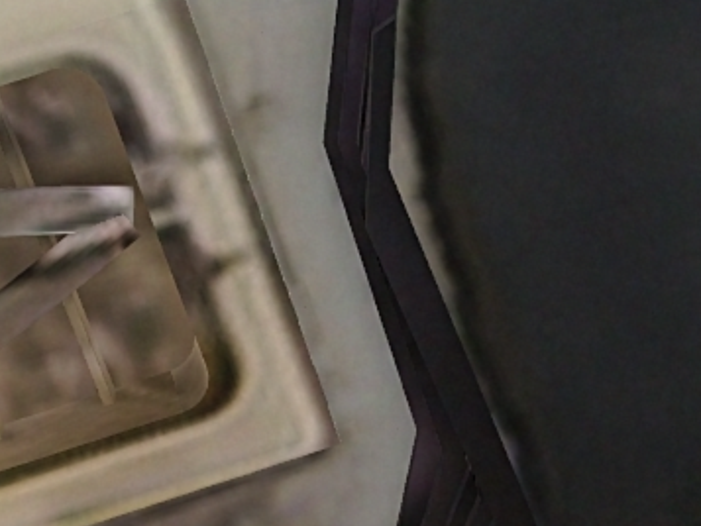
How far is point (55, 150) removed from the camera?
0.866 ft

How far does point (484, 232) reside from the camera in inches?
9.25

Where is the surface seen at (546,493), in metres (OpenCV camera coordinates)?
(0.025, 0.030, 0.247)

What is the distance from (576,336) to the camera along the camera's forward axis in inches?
9.47

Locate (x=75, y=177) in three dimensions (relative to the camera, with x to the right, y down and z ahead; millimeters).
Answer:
(-37, -11, 265)

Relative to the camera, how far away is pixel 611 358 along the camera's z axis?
24.2 centimetres

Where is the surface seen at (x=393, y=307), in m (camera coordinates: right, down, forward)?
(0.006, 0.006, 0.252)

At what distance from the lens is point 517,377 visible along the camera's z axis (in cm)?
24.2

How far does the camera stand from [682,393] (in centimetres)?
24.4

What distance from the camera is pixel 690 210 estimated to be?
0.236 metres

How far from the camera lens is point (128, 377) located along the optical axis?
27.4cm

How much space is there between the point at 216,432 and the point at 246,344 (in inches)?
0.52

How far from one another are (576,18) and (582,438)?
0.054 meters

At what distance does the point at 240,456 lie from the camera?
0.865 ft
